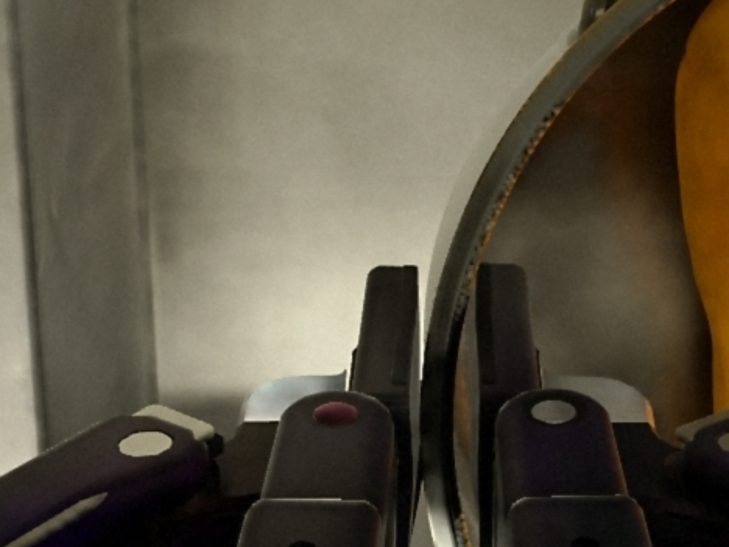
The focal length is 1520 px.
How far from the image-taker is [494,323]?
0.180 metres

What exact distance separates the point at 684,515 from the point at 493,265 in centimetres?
5.4

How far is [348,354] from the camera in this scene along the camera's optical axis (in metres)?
0.371

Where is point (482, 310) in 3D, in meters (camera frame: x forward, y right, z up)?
(0.182, 0.014, -0.004)

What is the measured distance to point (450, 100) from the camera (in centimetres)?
35.5

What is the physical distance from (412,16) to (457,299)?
0.605ft

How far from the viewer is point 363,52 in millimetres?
353

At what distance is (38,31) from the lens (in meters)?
0.296

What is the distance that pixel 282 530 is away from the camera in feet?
0.428

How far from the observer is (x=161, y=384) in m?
0.374

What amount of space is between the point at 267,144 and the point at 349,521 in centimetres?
23.4

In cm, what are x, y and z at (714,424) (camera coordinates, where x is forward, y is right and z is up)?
(15.2, 3.5, -1.5)

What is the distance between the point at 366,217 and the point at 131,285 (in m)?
0.057

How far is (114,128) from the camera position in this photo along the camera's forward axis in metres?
0.343

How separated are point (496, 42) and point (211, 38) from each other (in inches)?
2.59

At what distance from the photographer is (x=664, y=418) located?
0.244 meters

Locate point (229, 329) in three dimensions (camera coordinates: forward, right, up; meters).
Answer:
(0.370, -0.032, -0.014)
